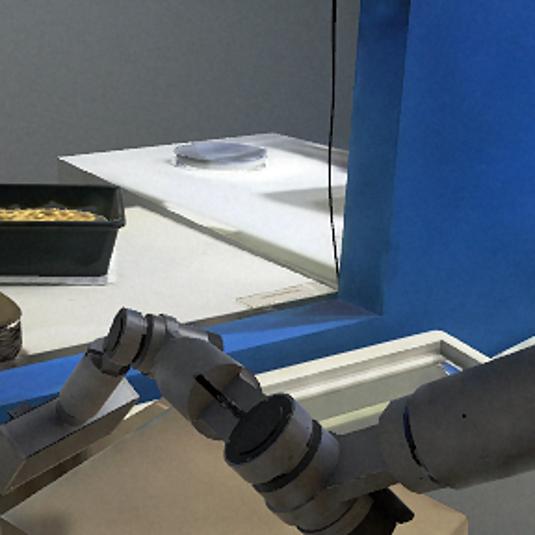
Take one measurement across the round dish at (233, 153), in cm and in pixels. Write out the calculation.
Physical size ≈ 23.4 cm
Opposite edges: (176, 156), (267, 156)
Apparent size = 267 − 176 = 91 px
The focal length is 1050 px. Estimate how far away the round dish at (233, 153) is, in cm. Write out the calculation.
Depth = focal length × physical size / apparent size = 1050 × 23.4 / 91 = 270.0 cm
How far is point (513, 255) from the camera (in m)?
1.75
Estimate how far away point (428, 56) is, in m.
1.53
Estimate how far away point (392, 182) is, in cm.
155.9
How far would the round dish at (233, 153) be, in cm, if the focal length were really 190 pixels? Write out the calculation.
Depth = focal length × physical size / apparent size = 190 × 23.4 / 91 = 48.9 cm
